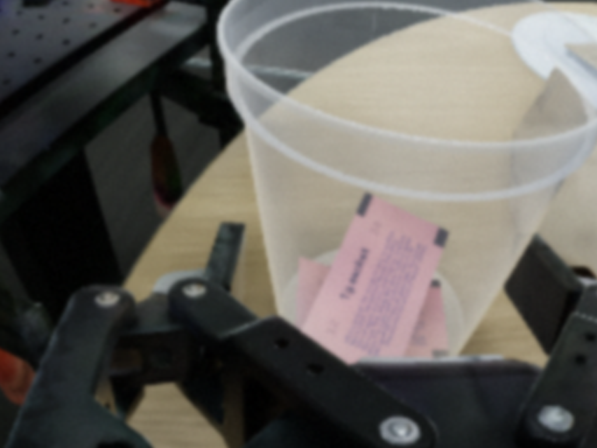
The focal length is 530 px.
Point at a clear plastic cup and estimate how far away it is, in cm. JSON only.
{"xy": [399, 94], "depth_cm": 17.2}
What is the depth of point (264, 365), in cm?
8.4
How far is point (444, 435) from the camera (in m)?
0.076
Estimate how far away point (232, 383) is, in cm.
9.4
